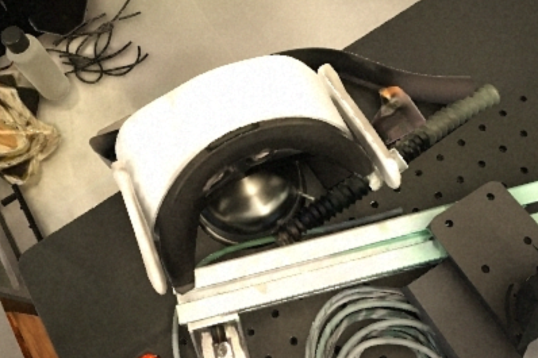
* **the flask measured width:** 0.07 m.
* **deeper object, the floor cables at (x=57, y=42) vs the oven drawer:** The floor cables.
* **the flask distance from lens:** 1.28 m.
